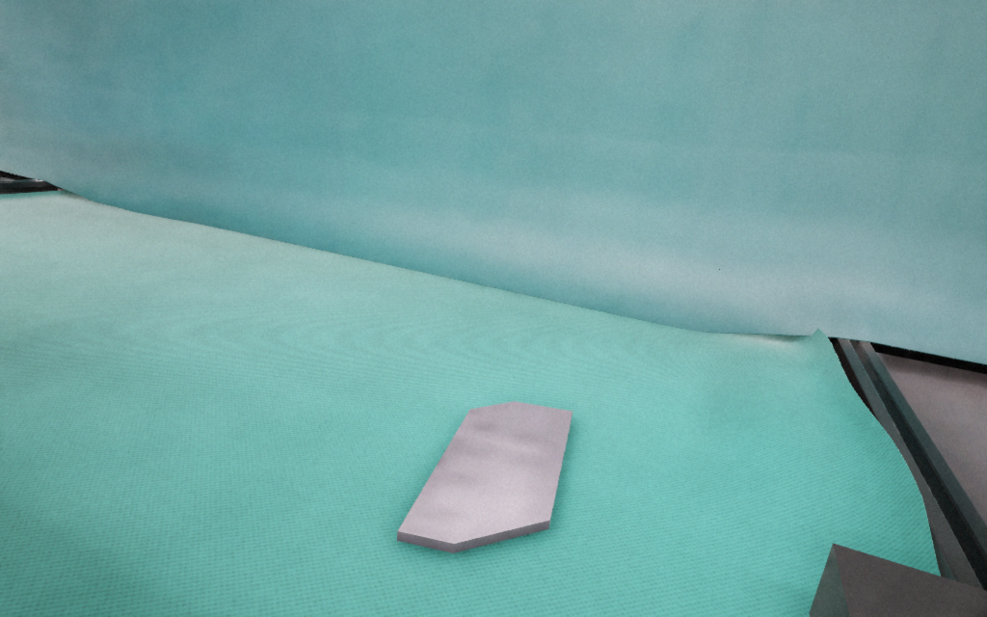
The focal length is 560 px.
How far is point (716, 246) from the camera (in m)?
0.401
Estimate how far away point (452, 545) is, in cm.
17.2
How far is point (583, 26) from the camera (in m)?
0.415
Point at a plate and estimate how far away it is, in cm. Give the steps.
Pixel: (486, 490)
Opposite edges: (436, 466), (556, 491)
Apparent size = sqrt((556 - 436)**2 + (491 - 466)**2) = 123 px
Real size ~ 4.5 cm
Distance from the camera = focal length * real size / apparent size = 560 * 4.5 / 123 = 20.5 cm
